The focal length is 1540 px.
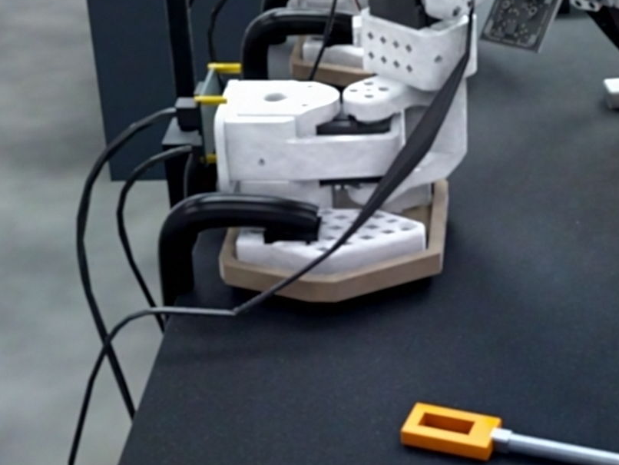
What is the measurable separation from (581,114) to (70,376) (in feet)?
4.098

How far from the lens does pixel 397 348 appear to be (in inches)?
27.11

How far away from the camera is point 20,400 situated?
1973mm

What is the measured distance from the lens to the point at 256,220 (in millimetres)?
713

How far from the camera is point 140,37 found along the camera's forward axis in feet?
7.738

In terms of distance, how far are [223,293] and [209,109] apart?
8.8cm

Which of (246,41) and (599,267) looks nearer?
(599,267)

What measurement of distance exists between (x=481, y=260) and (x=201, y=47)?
5.431 ft

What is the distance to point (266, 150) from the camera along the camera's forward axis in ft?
2.354

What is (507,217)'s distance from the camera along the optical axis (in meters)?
0.786

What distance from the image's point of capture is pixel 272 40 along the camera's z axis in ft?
3.047

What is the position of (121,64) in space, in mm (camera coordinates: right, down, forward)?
(-291, -260, 2383)

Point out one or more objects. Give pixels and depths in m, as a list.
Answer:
- orange-handled rod (490, 440): 0.616 m

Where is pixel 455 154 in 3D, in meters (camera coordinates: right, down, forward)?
(0.071, -0.038, 0.752)

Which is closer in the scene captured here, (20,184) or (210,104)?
(210,104)

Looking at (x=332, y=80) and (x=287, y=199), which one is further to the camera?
(x=332, y=80)

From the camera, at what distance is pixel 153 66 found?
2381mm

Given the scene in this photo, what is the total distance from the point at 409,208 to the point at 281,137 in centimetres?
9.1
